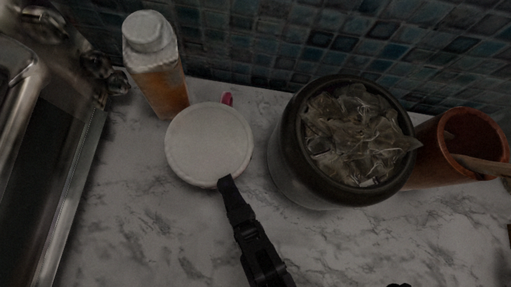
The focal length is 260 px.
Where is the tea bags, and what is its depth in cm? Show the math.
Location: (346, 145)
Opposite edges: (349, 119), (357, 159)
Span in the image = sqrt((357 - 349)^2 + (159 - 119)^2) = 41 px
True span ≈ 4.5 cm
Depth = focal length * true span / span in the image = 260 * 4.5 / 41 = 28.5 cm
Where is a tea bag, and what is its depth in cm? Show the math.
Location: (390, 137)
Opposite edges: (371, 122), (405, 155)
Span in the image = sqrt((405 - 371)^2 + (155 - 122)^2) = 47 px
True span ≈ 5.1 cm
Depth = focal length * true span / span in the image = 260 * 5.1 / 47 = 28.2 cm
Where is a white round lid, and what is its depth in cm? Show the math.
Location: (227, 135)
Opposite edges: (167, 161), (250, 127)
Span in the image = sqrt((250 - 167)^2 + (161 - 127)^2) = 90 px
True span ≈ 11.2 cm
Depth = focal length * true span / span in the image = 260 * 11.2 / 90 = 32.4 cm
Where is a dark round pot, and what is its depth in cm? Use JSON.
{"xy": [301, 175], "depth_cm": 28.2}
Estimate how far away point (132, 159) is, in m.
0.399
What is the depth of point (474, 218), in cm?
43.5
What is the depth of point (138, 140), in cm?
40.8
